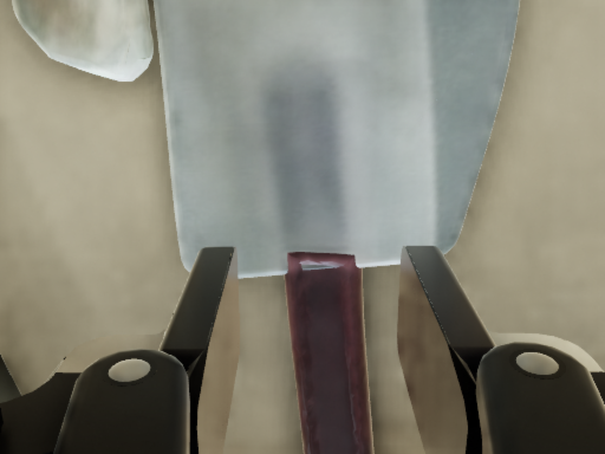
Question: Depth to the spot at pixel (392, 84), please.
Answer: 121 millimetres

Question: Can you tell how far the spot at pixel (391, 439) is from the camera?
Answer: 163 millimetres

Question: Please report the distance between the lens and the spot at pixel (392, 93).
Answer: 122 millimetres

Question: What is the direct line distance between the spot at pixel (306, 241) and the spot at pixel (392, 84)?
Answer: 37 millimetres

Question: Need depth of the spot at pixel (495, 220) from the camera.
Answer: 137 millimetres

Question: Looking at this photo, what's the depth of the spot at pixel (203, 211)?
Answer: 133 millimetres

